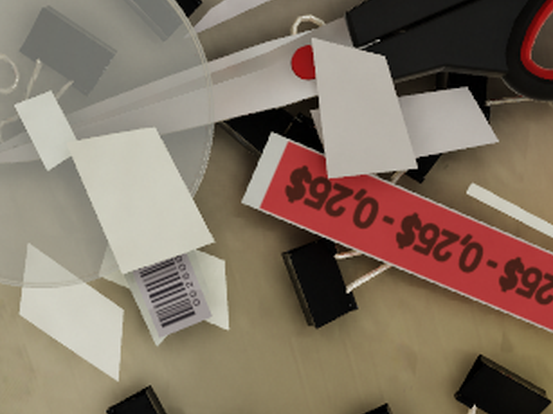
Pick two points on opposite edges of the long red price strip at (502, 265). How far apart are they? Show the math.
Real size ~ 2.2 cm
Endpoints: (487, 303), (515, 238)
Size in pixels = sqrt((515 - 487)**2 + (303 - 238)**2) = 71 px
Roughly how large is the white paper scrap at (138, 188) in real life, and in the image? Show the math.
Real size ~ 4.0 cm
Endpoints: (114, 133), (168, 258)
Size in pixels = sqrt((168 - 114)**2 + (258 - 133)**2) = 136 px
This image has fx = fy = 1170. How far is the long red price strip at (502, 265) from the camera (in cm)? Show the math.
Depth = focal length * real size / size in pixels = 1170 * 2.2 / 71 = 36.3 cm
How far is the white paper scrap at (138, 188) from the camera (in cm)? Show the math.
Depth = focal length * real size / size in pixels = 1170 * 4.0 / 136 = 34.4 cm
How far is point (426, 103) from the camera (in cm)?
35.1
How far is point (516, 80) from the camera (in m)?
0.341
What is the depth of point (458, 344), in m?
0.377
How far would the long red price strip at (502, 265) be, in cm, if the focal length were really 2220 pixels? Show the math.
Depth = focal length * real size / size in pixels = 2220 * 2.2 / 71 = 68.8 cm
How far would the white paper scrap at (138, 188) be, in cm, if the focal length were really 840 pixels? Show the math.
Depth = focal length * real size / size in pixels = 840 * 4.0 / 136 = 24.7 cm
